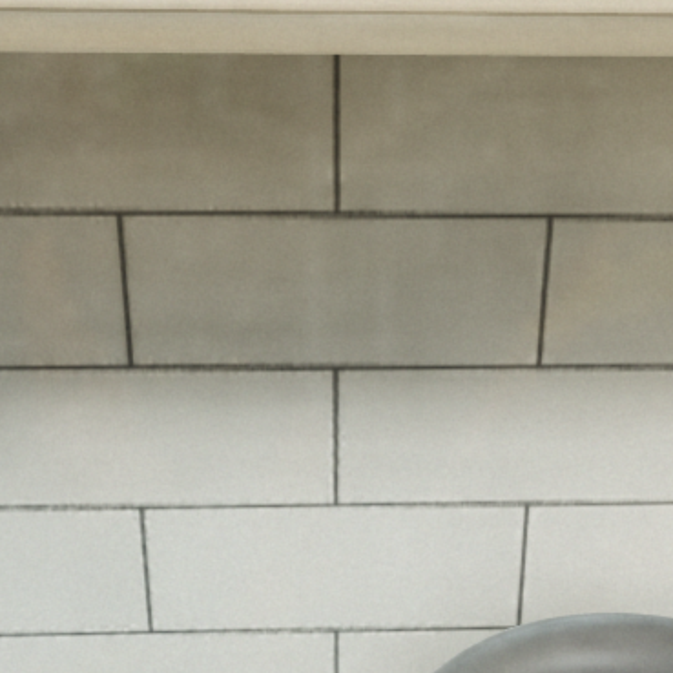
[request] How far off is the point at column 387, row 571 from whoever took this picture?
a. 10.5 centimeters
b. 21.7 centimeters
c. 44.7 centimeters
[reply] b
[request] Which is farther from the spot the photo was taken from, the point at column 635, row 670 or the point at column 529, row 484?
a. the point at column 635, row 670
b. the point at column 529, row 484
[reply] b
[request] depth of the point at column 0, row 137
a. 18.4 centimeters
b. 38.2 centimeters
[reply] a
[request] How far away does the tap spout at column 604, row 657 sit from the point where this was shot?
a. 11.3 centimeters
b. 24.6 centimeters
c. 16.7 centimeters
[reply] c
